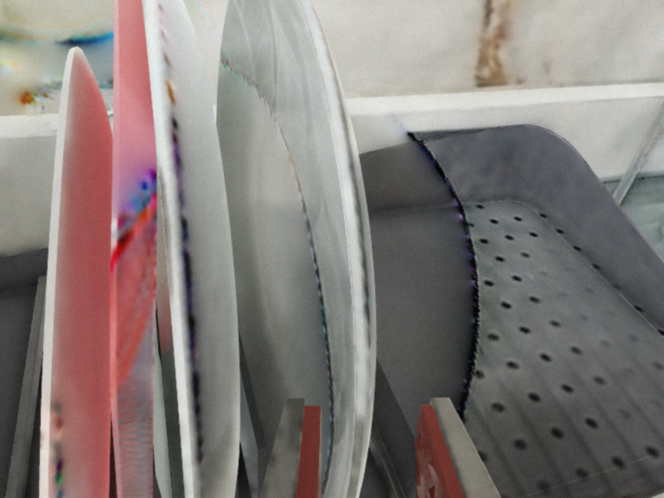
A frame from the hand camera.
Camera distance of the thin red slab near (130, 450)? In millimeters, please. Format: JSON

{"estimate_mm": 91}

Are the camera and the surface at (315, 203) more than 400 mm apart? Format: JSON

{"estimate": false}

What depth would a depth sensor at the camera report for the surface at (392, 296)? In millimeters, please. Format: JSON

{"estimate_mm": 289}

Camera-to-surface at (133, 128) range? In millimeters, please. Format: JSON

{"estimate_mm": 86}

If I'm looking through this camera, how far away is the surface at (408, 233)? In millimeters, please. Format: JSON

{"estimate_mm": 335}

I'm trying to figure out if the surface at (136, 38) or the surface at (491, 251) is closer to the camera. Which? Format: JSON

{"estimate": "surface at (136, 38)"}

